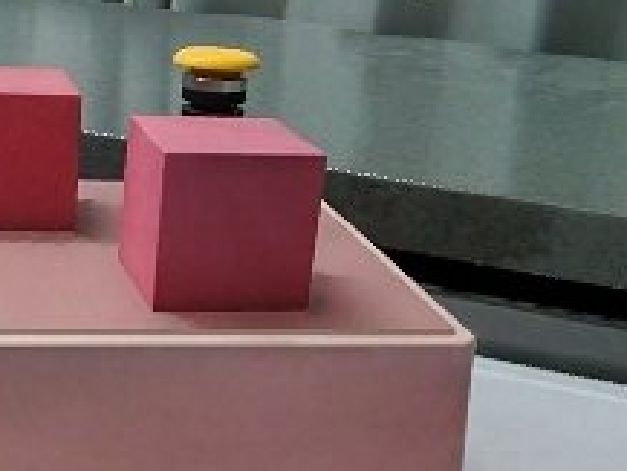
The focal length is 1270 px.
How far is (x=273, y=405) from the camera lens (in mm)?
446

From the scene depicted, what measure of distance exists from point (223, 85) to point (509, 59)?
724 millimetres

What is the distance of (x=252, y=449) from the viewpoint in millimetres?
447

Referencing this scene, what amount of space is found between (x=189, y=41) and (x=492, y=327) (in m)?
0.513

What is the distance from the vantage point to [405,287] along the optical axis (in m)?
0.511

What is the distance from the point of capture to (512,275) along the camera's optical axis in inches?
44.73

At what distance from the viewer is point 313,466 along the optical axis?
45.6 cm

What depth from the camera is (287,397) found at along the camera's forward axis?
0.447m

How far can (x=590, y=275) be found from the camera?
0.707 metres

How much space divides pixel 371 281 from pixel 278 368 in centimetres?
8.2

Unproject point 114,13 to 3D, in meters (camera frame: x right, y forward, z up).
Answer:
(-0.206, 1.308, 0.230)

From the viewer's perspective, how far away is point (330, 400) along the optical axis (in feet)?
1.485

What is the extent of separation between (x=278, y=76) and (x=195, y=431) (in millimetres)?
608

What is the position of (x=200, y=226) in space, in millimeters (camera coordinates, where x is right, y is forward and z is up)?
(-40, 446, 3)

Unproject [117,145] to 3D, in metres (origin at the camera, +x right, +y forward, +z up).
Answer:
(-0.117, 0.751, 0.054)

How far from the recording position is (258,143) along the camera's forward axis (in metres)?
0.462
